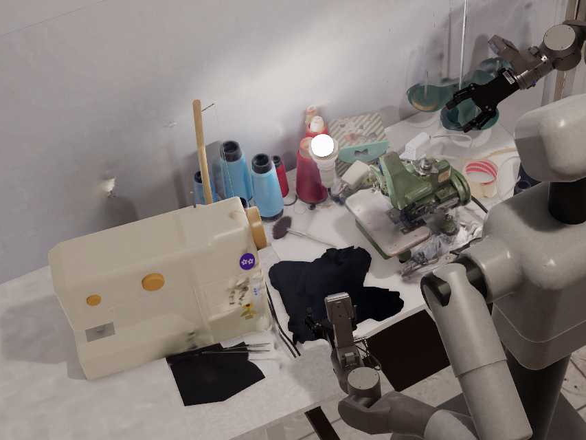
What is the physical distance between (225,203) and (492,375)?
26.18 inches

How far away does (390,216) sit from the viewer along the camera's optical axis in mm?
2037

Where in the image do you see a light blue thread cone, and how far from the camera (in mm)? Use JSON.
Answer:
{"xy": [262, 198], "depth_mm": 2151}

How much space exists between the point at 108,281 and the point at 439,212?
753mm

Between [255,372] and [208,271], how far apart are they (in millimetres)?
261

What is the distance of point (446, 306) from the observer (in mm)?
1506

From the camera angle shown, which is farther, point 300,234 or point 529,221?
point 300,234

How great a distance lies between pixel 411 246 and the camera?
1.985 m

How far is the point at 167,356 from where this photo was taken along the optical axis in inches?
78.50

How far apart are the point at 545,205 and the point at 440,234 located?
587 mm

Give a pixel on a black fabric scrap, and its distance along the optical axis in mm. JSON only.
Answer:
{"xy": [197, 380], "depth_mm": 1951}

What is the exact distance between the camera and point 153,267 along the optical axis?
5.884 feet

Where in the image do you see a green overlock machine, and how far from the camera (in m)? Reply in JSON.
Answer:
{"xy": [422, 191], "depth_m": 1.977}

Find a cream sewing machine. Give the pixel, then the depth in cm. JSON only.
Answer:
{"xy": [151, 261], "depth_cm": 178.9}

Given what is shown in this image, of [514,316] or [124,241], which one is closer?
[514,316]

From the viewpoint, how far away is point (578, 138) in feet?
4.542

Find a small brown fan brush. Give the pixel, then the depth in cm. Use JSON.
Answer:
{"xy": [282, 230], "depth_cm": 218.9}

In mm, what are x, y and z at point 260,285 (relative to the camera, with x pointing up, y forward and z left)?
(-136, 1903, 67)

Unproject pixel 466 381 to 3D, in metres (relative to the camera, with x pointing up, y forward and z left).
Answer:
(-0.260, 1.484, -0.281)

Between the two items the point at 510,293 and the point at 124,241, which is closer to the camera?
the point at 510,293

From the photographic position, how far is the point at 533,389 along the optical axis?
6.196 ft

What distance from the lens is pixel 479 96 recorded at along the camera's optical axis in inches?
77.59
